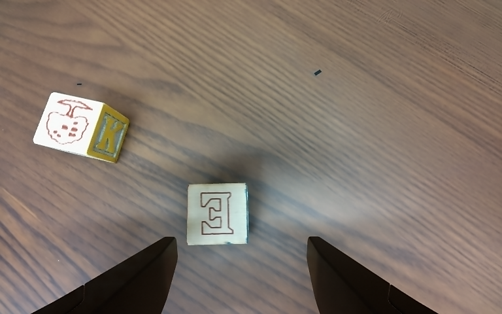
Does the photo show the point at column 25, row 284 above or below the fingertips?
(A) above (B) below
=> (B)
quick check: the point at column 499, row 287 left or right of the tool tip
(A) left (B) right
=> (B)
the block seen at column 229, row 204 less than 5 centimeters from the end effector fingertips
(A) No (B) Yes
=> (B)
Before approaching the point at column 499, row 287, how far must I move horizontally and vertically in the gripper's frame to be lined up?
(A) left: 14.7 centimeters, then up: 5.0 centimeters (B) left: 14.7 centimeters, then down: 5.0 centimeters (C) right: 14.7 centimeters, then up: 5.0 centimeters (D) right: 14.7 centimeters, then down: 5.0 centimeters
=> (D)
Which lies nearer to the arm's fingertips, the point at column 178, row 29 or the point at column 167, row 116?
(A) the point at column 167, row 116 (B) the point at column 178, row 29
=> (A)
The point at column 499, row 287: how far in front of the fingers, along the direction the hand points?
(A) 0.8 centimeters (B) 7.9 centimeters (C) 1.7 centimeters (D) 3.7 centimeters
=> (D)
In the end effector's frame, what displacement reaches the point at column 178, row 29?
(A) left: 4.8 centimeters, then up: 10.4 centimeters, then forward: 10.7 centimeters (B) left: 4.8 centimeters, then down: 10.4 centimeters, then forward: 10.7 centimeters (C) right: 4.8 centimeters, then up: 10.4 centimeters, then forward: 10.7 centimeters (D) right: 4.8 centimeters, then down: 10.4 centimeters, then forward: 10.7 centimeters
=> (A)
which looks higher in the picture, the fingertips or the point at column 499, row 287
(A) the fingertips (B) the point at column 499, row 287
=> (A)
